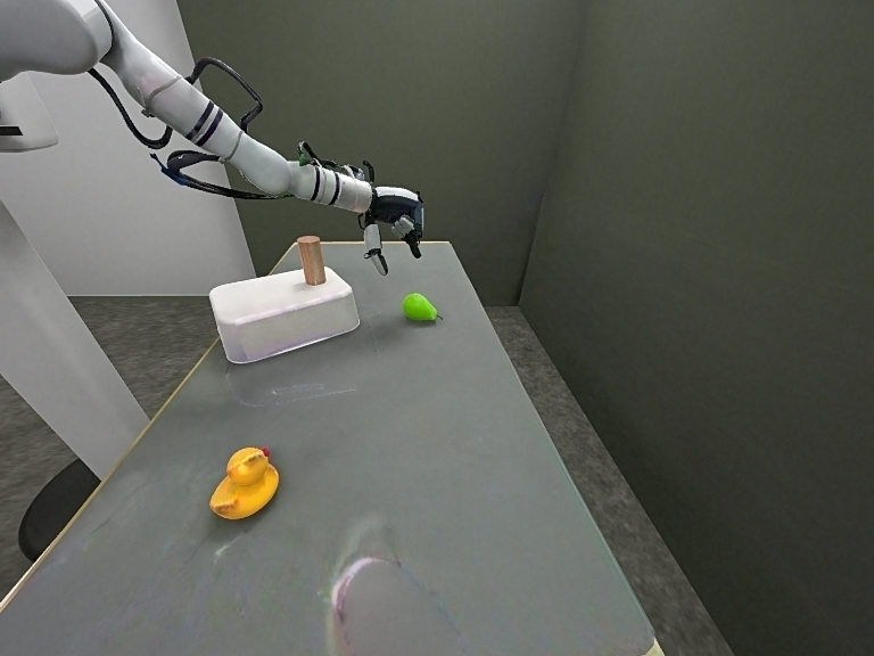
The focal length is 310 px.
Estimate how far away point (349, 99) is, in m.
1.664
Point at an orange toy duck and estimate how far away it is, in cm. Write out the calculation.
Position in the image: (252, 477)
Edge pixels: (227, 473), (272, 495)
Size in pixels = sqrt((272 - 227)**2 + (495 - 473)**2) = 50 px
Actual size ~ 5.9 cm
Distance = focal length * actual size / size in pixels = 310 * 5.9 / 50 = 36.6 cm
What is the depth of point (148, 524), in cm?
36.4
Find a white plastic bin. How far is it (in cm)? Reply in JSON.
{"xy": [285, 325], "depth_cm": 62.2}
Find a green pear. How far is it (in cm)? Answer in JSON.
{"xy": [415, 309], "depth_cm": 73.0}
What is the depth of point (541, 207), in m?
2.071
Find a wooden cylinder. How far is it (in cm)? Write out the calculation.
Position in the image: (315, 260)
Edge pixels: (307, 235), (317, 285)
Size in pixels = sqrt((317 - 307)**2 + (285 - 235)**2) = 51 px
Actual size ~ 10.6 cm
Distance = focal length * actual size / size in pixels = 310 * 10.6 / 51 = 64.4 cm
